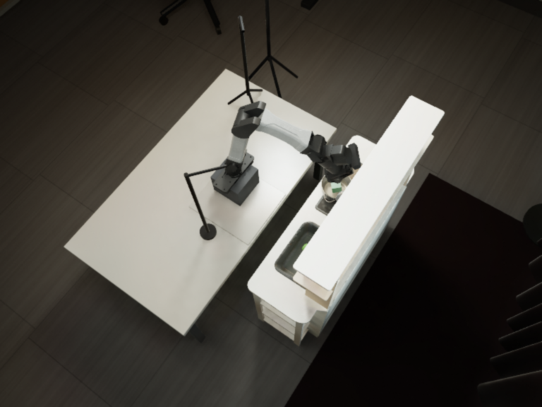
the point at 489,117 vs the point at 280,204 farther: point at 489,117
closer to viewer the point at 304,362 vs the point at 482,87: point at 304,362
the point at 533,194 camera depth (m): 2.49
